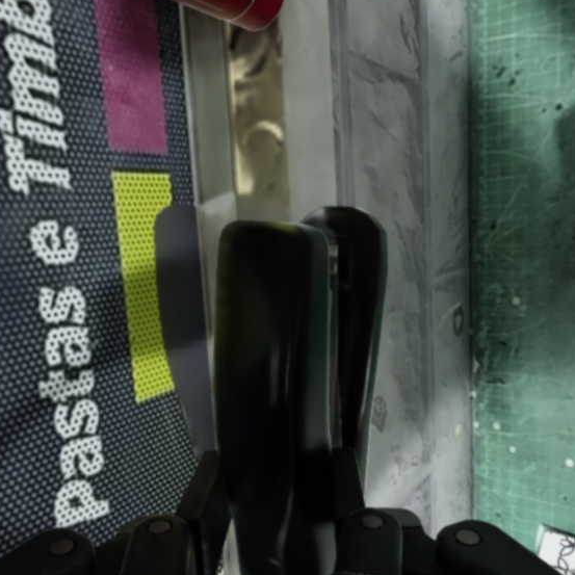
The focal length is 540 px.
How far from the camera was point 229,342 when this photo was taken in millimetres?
137

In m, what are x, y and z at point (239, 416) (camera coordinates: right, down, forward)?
(-0.012, 0.033, 0.138)

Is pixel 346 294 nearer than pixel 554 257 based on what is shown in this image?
Yes

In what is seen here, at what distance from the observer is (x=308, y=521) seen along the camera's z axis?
142mm

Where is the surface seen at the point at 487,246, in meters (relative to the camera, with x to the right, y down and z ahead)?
(0.158, -0.032, 0.421)

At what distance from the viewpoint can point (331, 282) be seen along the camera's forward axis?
0.489 feet

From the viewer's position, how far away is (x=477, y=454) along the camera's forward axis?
0.45 metres

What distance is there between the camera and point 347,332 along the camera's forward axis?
0.17 meters

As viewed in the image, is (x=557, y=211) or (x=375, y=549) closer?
(x=375, y=549)

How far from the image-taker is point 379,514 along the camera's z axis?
0.11m

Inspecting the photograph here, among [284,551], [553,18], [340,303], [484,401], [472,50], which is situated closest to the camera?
[284,551]

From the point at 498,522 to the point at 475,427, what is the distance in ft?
0.27

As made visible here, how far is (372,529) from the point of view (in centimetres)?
10.5

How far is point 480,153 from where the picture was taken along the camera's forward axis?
0.41 meters

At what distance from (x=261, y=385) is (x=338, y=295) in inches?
1.82

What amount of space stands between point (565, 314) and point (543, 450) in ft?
0.36

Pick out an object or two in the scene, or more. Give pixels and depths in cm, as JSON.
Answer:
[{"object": "black stapler", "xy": [292, 366], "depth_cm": 13.0}]

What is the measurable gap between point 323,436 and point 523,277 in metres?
0.32
